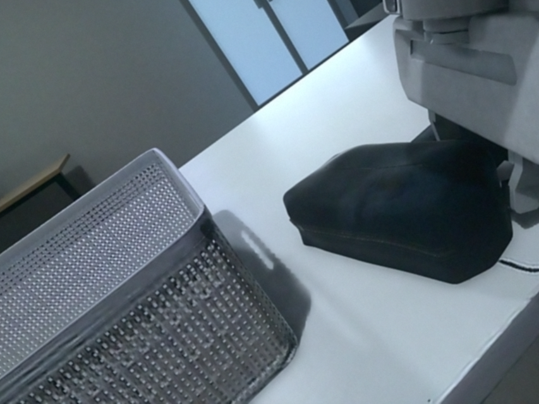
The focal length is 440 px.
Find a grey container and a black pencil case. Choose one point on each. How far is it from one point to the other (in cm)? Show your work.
Grey container: at (211, 330), depth ≈ 26.1 cm
Black pencil case: at (440, 196), depth ≈ 26.7 cm
Gap in the image plane ≈ 15.8 cm
Depth gap = 26.7 - 26.1 = 0.6 cm
Total distance = √(gap in the image plane² + depth gap²) = √(15.8² + 0.6²) = 15.8 cm
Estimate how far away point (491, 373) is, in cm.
23.4
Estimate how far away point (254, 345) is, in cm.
27.9
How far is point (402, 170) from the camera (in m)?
0.305
